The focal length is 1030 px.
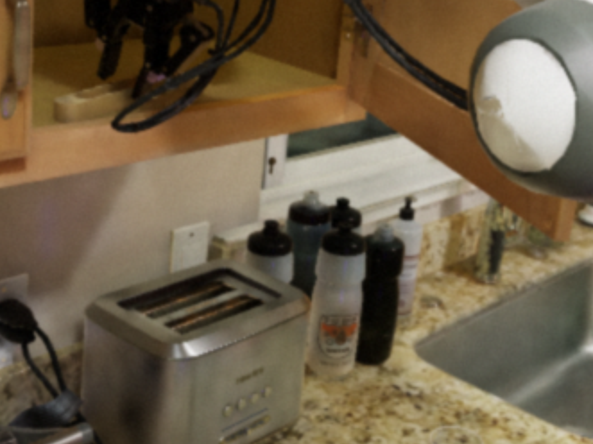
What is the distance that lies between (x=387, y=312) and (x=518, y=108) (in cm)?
110.1

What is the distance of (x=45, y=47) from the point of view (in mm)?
1218

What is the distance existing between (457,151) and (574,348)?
4.547ft

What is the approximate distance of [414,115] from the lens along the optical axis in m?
1.025

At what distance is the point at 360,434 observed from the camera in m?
1.439

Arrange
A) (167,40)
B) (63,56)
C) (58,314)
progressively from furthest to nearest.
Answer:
(58,314) > (63,56) > (167,40)

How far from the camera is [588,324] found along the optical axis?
2.225 meters

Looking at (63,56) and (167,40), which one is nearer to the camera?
(167,40)

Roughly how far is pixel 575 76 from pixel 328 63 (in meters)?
0.757

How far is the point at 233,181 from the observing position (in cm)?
153.3

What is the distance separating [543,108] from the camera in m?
0.490

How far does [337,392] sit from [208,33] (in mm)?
739

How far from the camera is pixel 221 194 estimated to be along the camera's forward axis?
1.523 meters

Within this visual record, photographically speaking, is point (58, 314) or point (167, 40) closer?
point (167, 40)

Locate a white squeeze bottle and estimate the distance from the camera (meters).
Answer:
[343,332], 1.545 meters

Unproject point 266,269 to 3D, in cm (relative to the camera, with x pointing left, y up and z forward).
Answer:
(4.3, -6.7, 148.5)

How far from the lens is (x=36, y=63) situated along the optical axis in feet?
3.750

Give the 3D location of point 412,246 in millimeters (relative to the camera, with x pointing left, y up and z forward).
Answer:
(-196, -41, 1726)
